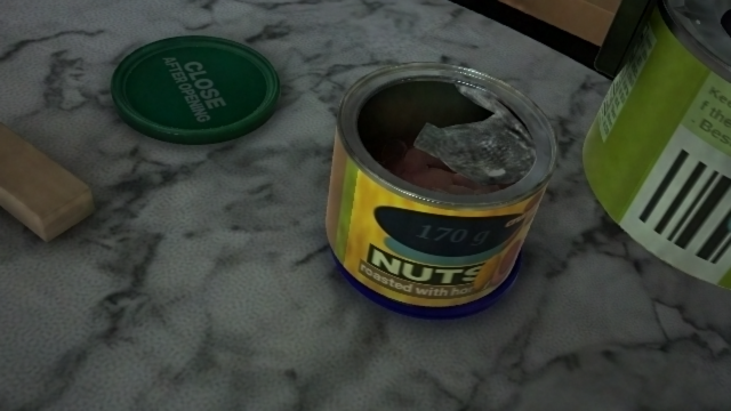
Query: Okay, the wooden block at (51, 186) versus the green lid at (225, 80): which one's closer to the camera? Return JSON.
Result: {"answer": "wooden block"}
Query: Tell me the distance from the viewpoint to the spot at pixel (442, 234). (in inches) Roughly is fine. Return JSON.
Result: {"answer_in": 10}
Query: Between the spot at pixel (604, 114) and the spot at pixel (31, 313), which is nearer the lens? Return JSON.
Result: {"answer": "spot at pixel (604, 114)"}
